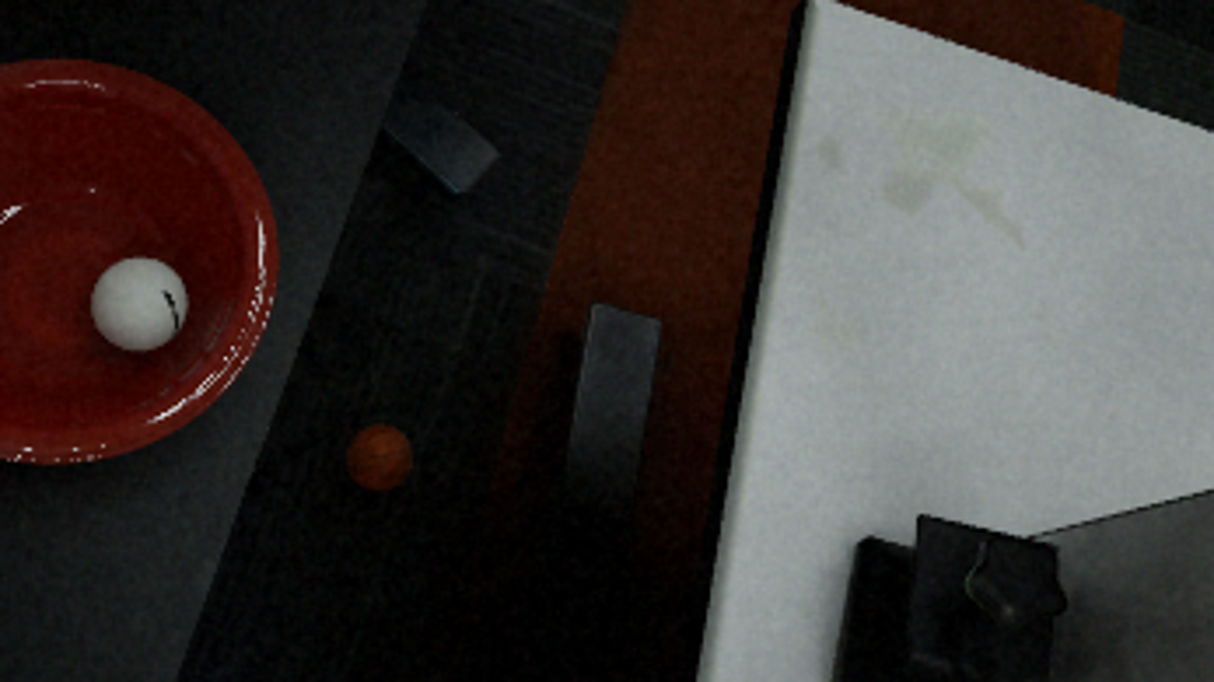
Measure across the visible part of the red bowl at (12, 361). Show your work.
True size ≈ 17.4 cm
Edges: (55, 59), (55, 464)
Size in the image = 464 − 59 = 405 px
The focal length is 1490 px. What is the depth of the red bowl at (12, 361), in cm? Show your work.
Distance from the camera = focal length × true size / size in the image = 1490 × 17.4 / 405 = 64.0 cm
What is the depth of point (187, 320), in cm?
65.2
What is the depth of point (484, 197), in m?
1.539
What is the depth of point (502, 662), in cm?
137.8
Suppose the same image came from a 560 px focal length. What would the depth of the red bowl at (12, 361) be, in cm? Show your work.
Distance from the camera = focal length × true size / size in the image = 560 × 17.4 / 405 = 24.1 cm
